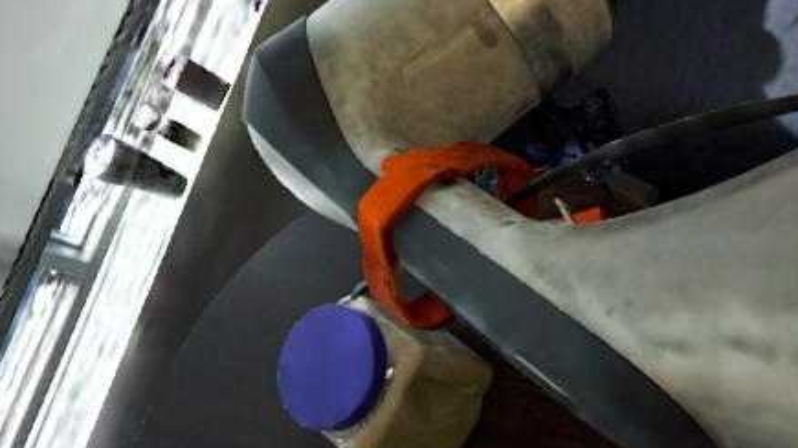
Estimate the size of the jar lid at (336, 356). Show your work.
Actual size: about 9.1 cm
Endpoints: (312, 429), (353, 306)
Apparent size = sqrt((353 - 312)^2 + (429 - 306)^2) = 130 px
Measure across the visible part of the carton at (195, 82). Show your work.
Actual size: about 10.2 cm
Endpoints: (168, 68), (225, 98)
Apparent size = sqrt((225 - 168)^2 + (98 - 68)^2) = 64 px
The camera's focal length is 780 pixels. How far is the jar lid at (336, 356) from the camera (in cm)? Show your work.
Distance = focal length * actual size / apparent size = 780 * 9.1 / 130 = 54.6 cm
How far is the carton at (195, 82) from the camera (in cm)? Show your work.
Distance = focal length * actual size / apparent size = 780 * 10.2 / 64 = 124.3 cm
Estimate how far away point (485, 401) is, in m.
0.666
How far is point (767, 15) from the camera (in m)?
1.304
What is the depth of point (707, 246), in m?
0.200
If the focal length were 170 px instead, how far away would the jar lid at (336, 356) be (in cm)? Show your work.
Distance = focal length * actual size / apparent size = 170 * 9.1 / 130 = 11.9 cm
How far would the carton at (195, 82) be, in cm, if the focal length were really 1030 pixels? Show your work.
Distance = focal length * actual size / apparent size = 1030 * 10.2 / 64 = 164.2 cm
